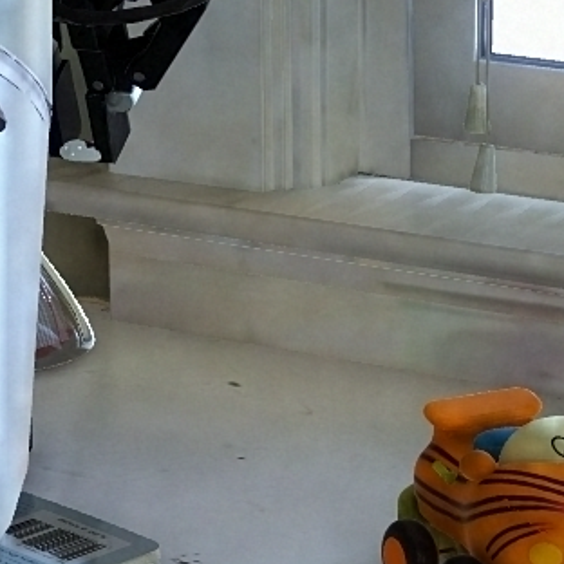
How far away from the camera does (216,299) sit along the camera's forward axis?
1.57m

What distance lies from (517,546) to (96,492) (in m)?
0.23

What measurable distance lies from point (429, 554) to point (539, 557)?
59mm

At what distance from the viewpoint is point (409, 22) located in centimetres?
155.1

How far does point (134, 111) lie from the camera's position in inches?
61.88

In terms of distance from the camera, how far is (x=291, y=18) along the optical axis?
1534 mm

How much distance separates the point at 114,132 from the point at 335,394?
0.638 feet

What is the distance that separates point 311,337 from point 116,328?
101 mm

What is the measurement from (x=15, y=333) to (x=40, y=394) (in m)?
0.91

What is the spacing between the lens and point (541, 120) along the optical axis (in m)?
1.53

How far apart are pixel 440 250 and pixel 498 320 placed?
0.160ft

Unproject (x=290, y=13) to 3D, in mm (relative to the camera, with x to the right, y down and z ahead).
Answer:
(4, -121, 1533)

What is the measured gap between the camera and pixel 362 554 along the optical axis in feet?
4.29

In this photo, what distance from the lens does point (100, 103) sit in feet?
4.42

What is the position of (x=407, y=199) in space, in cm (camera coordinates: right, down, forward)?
(5.7, -3.7, 153.6)

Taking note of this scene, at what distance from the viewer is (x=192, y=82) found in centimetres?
155.3

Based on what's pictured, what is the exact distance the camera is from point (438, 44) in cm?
155.0

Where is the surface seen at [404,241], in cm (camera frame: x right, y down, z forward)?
(5.3, -1.8, 148.2)
